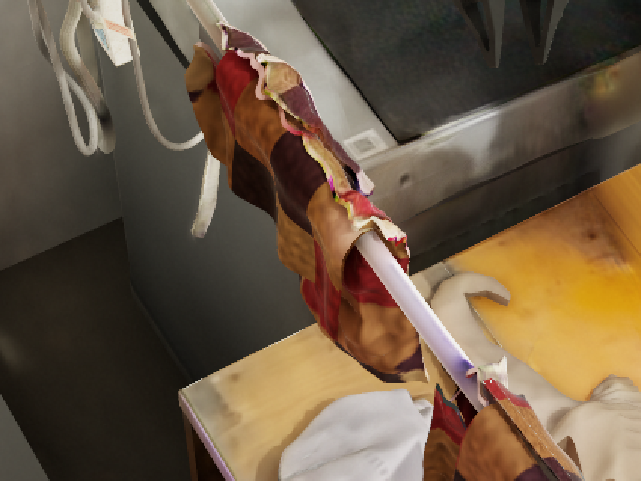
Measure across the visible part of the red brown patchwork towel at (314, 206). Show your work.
True size: about 31.0 cm
Edges: (221, 60), (427, 384)
Size in pixels = sqrt((427 - 221)^2 + (384 - 60)^2) = 384 px
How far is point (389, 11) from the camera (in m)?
2.456
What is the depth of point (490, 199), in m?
2.493
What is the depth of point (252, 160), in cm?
180.5
